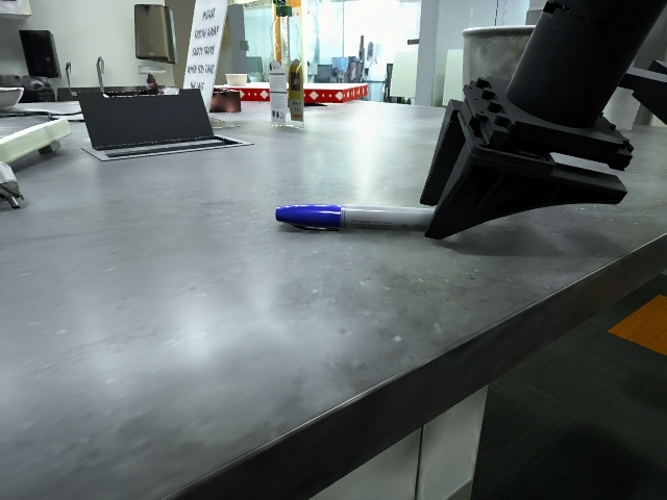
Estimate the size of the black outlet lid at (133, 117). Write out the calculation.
True size ≈ 19.7 cm
Edges: (84, 119), (208, 115)
Apparent size = sqrt((208 - 84)^2 + (119 - 115)^2) = 124 px
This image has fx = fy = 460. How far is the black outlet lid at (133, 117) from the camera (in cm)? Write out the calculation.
Depth = focal length * true size / apparent size = 460 * 19.7 / 124 = 73.1 cm
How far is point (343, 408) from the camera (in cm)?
17.3
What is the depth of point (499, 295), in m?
0.255
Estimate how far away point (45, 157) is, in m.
0.631
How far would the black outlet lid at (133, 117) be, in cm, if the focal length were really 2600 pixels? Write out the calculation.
Depth = focal length * true size / apparent size = 2600 * 19.7 / 124 = 413.1 cm
